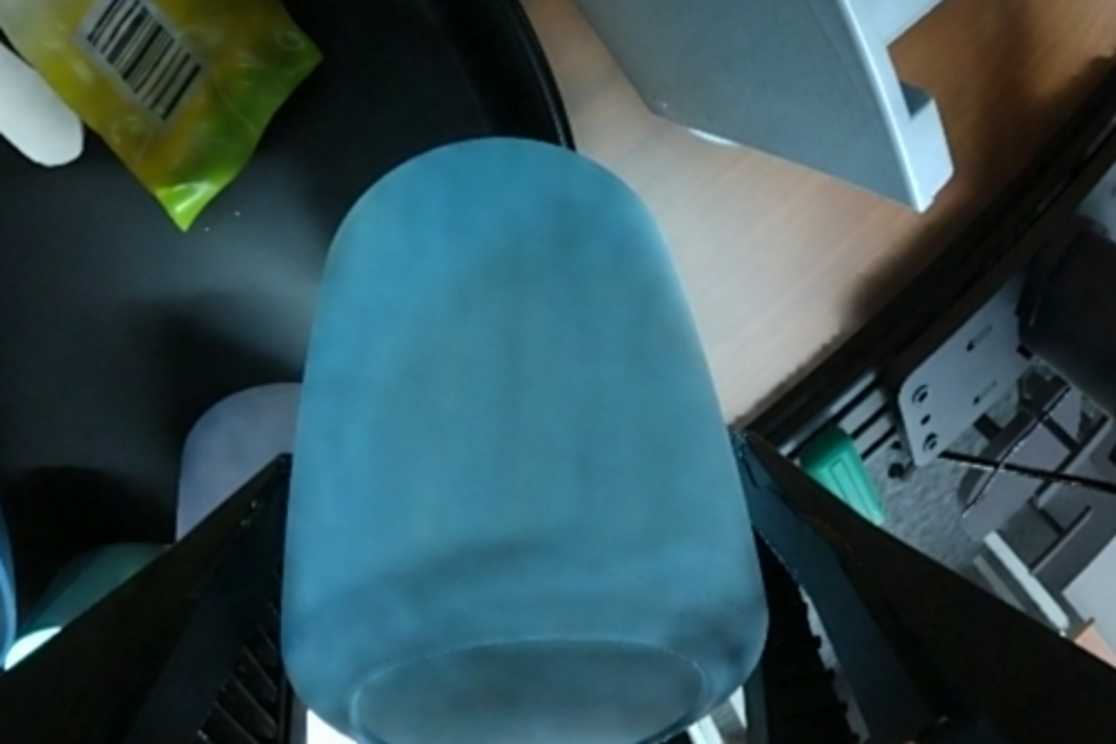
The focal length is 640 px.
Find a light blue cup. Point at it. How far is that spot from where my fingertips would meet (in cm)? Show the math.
Where the fingertips would meet: pixel (510, 484), depth: about 9.8 cm
Light blue cup: pixel (523, 530), depth: about 5.2 cm
Ahead = object depth - fingertip depth = 5.2 - 9.8 = -4.6 cm
Right of the fingertips: about 0.1 cm
Down from the fingertips: about -0.6 cm
Straight-line distance = sqrt(ahead^2 + right^2 + down^2) = sqrt((-4.6)^2 + 0.1^2 + (-0.6)^2) = 4.6 cm
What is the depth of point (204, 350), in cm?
16.6
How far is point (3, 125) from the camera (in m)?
0.113
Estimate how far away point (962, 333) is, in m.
0.199
